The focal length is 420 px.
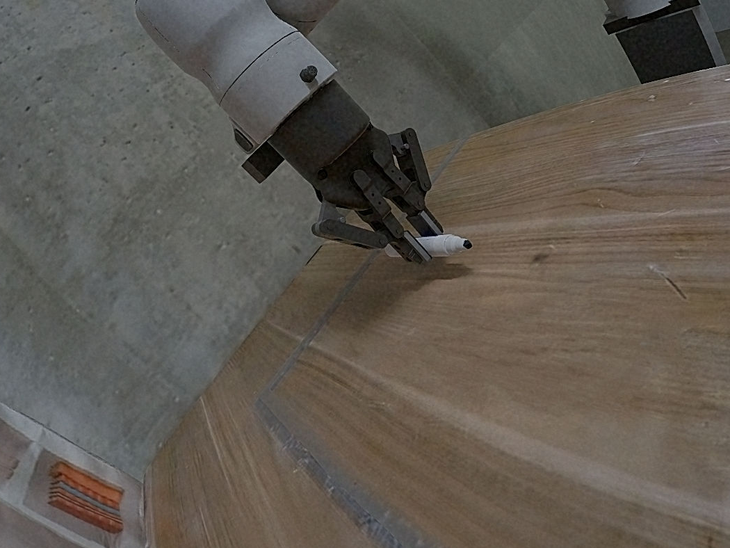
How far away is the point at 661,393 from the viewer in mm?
157

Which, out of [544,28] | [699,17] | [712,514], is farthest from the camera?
[544,28]

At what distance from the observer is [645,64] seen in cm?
49.4

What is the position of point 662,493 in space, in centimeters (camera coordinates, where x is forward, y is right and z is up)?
(12.5, 12.6, -9.0)

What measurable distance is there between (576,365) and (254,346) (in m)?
0.502

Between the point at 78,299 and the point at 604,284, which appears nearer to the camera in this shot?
the point at 604,284

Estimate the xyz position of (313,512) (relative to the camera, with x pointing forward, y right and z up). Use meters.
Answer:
(0.267, -0.037, -0.173)

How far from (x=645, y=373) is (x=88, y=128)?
0.755 metres

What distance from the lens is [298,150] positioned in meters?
0.302

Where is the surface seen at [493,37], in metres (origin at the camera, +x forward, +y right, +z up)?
(0.949, 0.342, 0.630)

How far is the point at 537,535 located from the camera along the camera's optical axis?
15.3 cm

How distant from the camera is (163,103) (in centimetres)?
60.1

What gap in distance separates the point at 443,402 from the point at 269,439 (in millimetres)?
207

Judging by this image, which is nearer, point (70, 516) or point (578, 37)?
point (70, 516)

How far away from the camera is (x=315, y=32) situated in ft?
2.377

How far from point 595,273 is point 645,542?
171mm

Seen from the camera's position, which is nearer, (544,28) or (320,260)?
(320,260)

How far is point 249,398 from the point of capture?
49.0 centimetres

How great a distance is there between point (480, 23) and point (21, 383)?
127.3 cm

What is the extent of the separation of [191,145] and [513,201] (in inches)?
20.36

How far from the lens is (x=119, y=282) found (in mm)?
578

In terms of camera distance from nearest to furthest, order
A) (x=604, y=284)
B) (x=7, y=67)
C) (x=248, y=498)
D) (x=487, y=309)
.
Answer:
(x=604, y=284) → (x=487, y=309) → (x=248, y=498) → (x=7, y=67)

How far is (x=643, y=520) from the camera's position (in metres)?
0.123
